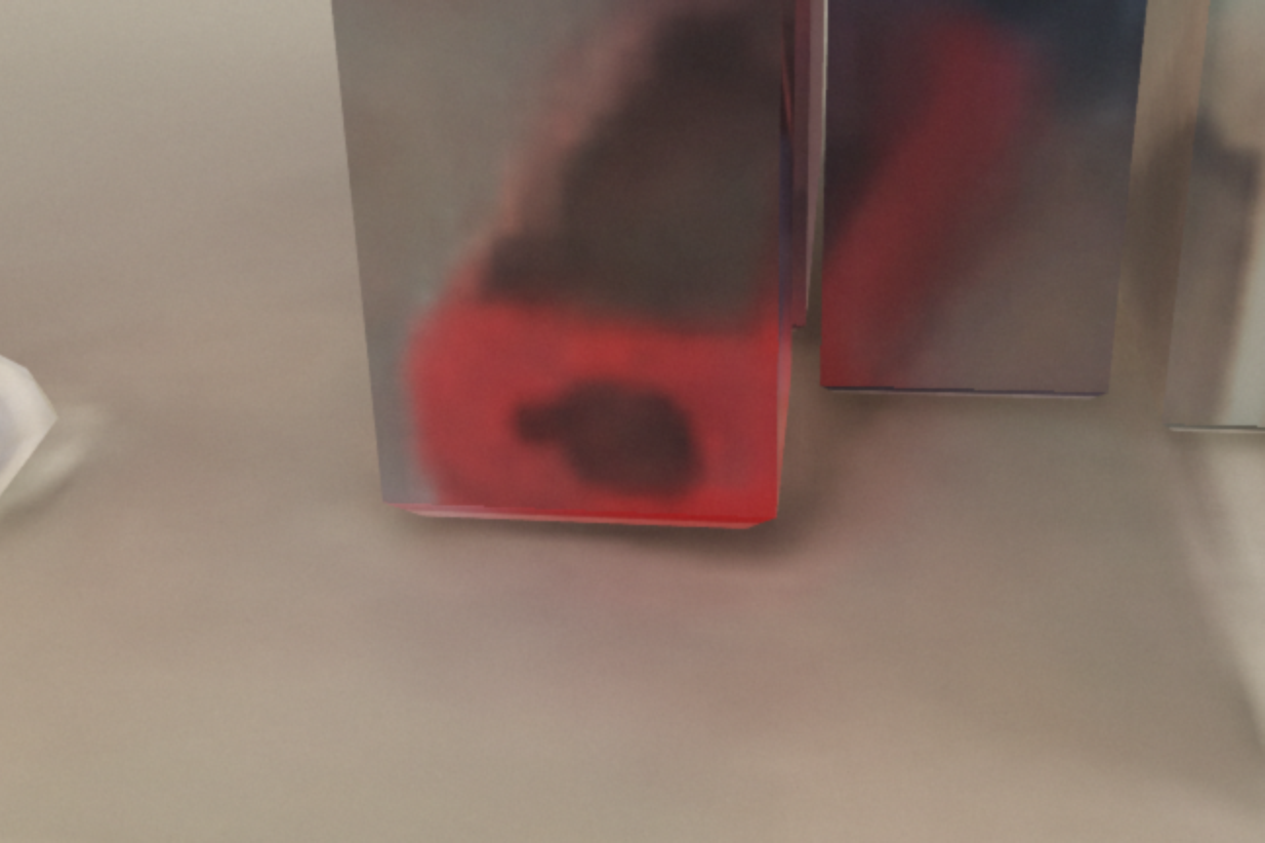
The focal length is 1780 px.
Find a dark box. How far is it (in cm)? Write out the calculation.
Location: (996, 118)
Opposite edges: (823, 193), (1127, 200)
Span in the image = sqrt((1127 - 823)^2 + (200 - 193)^2) = 304 px
Physical span: about 3.9 cm
Distance = focal length * physical span / span in the image = 1780 * 3.9 / 304 = 22.8 cm
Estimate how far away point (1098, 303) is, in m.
0.239
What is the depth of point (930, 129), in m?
0.232
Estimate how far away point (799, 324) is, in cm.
27.1
